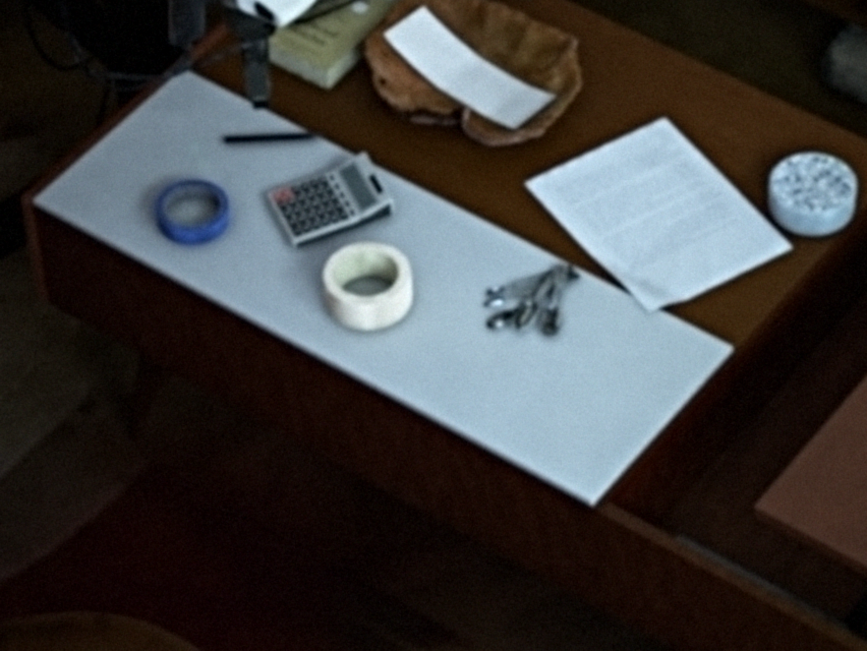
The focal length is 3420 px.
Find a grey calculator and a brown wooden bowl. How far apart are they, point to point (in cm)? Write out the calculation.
Grey calculator: at (317, 207), depth ≈ 429.1 cm
Brown wooden bowl: at (460, 13), depth ≈ 453.0 cm
Offset in the image plane ≈ 31.5 cm
Depth offset = 453.0 - 429.1 = 23.9 cm
Total distance = √(offset in the image plane² + depth offset²) = √(31.5² + 23.9²) = 39.5 cm
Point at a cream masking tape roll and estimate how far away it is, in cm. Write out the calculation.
Pixel: (393, 265)
Edge pixels: (324, 288), (410, 283)
Apparent span = √((410 - 324)² + (288 - 283)²) = 86 px
Actual span ≈ 10.5 cm
Distance = focal length · actual span / apparent span = 3420 · 10.5 / 86 = 417.6 cm
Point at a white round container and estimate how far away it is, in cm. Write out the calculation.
Pixel: (812, 180)
Edge pixels: (769, 194), (856, 194)
Apparent span = 856 - 769 = 87 px
Actual span ≈ 10.7 cm
Distance = focal length · actual span / apparent span = 3420 · 10.7 / 87 = 420.6 cm
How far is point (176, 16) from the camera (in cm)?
417.1
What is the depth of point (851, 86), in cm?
507.4
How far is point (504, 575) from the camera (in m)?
4.486
